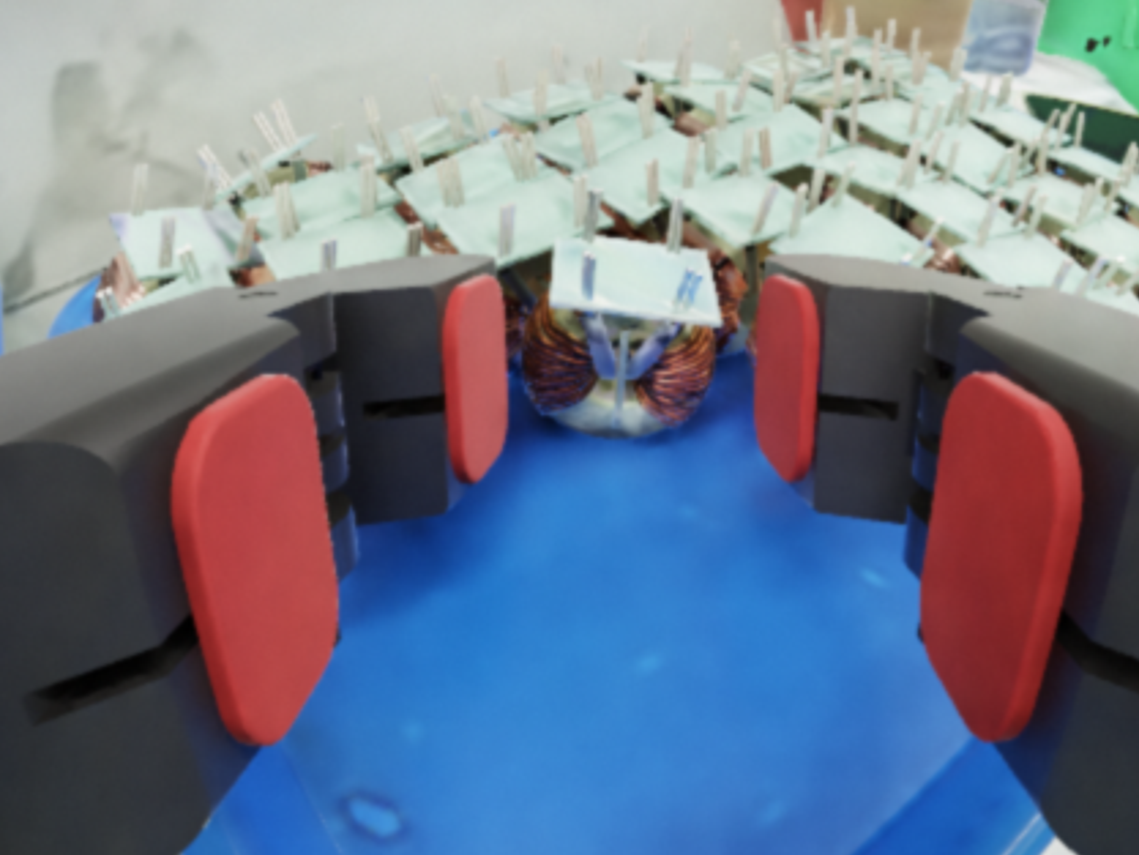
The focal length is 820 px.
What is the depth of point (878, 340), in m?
0.120
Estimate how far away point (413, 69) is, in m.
0.272
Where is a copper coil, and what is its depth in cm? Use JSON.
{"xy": [632, 320], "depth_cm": 16.8}
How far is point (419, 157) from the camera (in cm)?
20.0
